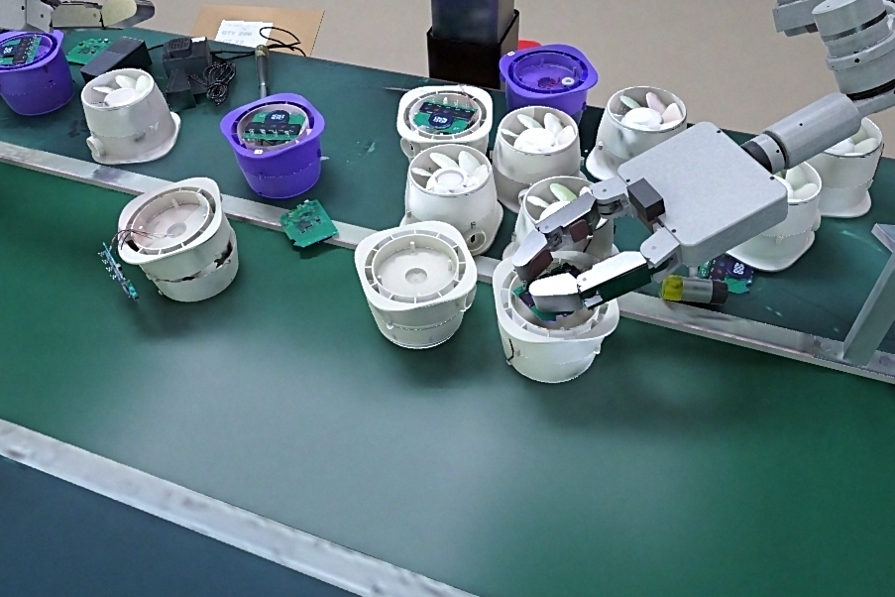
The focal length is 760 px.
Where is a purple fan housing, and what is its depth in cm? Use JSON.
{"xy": [566, 85], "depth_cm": 119.8}
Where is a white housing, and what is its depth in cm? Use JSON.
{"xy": [115, 121], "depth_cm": 120.1}
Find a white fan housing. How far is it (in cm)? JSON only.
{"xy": [193, 222], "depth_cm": 102.3}
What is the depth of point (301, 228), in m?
1.108
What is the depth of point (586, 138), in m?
1.234
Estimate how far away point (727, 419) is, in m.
0.877
